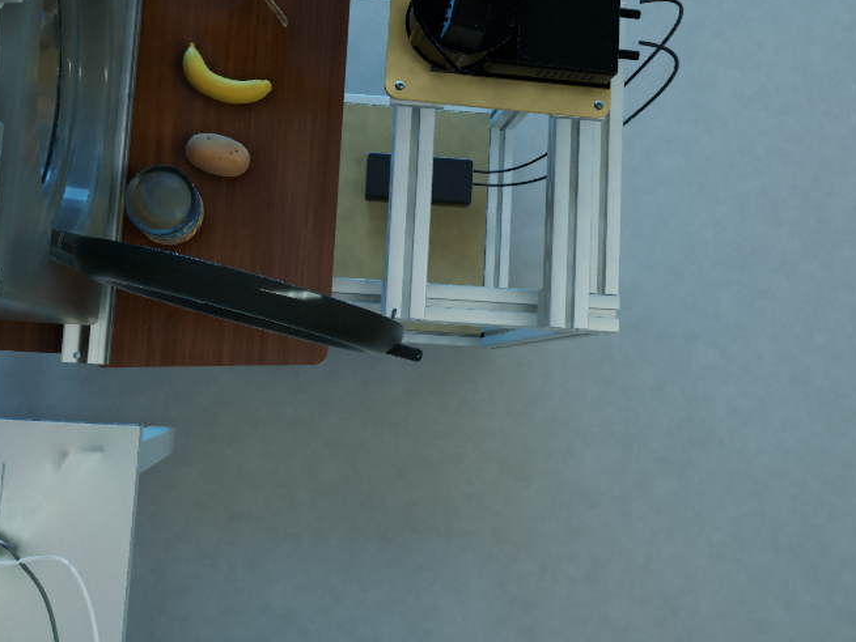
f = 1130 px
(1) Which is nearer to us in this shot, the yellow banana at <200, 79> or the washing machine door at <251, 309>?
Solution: The washing machine door.
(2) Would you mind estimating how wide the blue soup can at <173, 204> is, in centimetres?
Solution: 6.1 centimetres.
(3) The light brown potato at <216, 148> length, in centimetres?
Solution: 5.9 centimetres.
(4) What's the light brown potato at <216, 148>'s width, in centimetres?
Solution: 3.7 centimetres.
